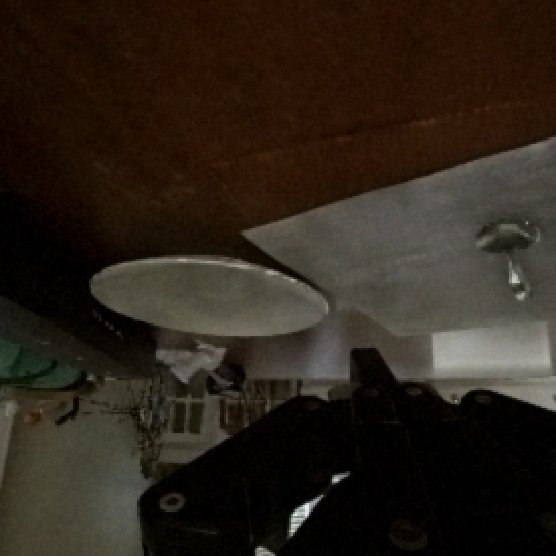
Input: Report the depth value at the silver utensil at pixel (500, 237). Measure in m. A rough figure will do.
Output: about 0.32 metres
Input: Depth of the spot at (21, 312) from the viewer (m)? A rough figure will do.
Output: about 0.34 metres
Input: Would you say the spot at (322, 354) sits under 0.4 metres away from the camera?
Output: no
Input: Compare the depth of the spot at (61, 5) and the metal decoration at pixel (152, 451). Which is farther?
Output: the metal decoration at pixel (152, 451)
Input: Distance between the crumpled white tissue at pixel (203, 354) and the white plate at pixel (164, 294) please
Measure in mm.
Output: about 286 millimetres
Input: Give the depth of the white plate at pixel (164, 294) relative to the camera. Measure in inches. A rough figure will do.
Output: about 18 inches
